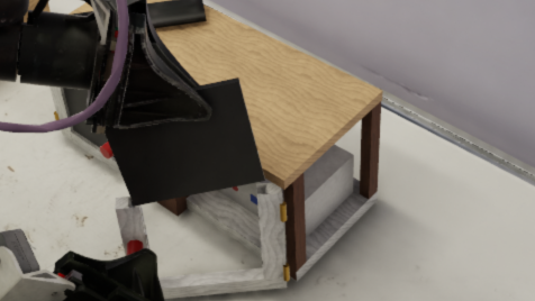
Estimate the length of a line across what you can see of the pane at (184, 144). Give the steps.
True size ≈ 12.0 cm
Edges: (117, 163), (251, 127)
Apparent size = √((251 − 117)² + (163 − 127)²) = 139 px
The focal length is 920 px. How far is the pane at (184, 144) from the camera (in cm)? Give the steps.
Depth = focal length × true size ÷ apparent size = 920 × 12.0 ÷ 139 = 79.4 cm
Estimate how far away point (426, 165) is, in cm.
101.5
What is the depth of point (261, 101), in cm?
88.8
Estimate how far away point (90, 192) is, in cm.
103.5
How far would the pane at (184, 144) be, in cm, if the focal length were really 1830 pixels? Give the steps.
Depth = focal length × true size ÷ apparent size = 1830 × 12.0 ÷ 139 = 158.0 cm
